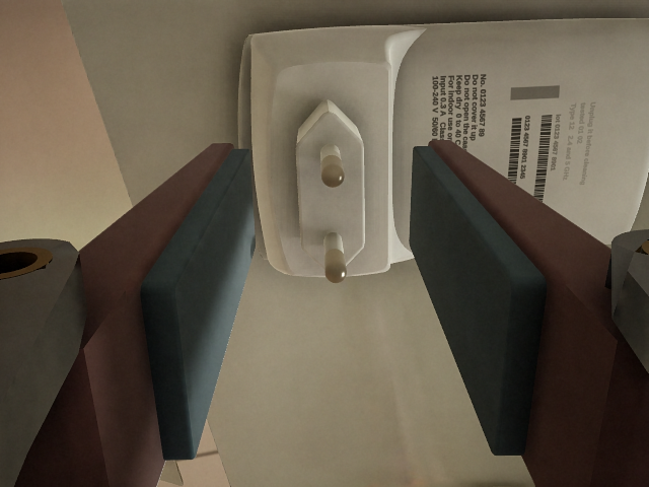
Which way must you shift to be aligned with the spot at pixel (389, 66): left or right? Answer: right
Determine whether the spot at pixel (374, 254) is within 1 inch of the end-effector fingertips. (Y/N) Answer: N
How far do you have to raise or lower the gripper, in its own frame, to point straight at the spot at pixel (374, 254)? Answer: down by 2.2 centimetres
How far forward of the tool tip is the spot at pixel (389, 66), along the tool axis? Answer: around 2.9 centimetres
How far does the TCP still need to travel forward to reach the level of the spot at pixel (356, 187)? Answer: around 1.0 centimetres
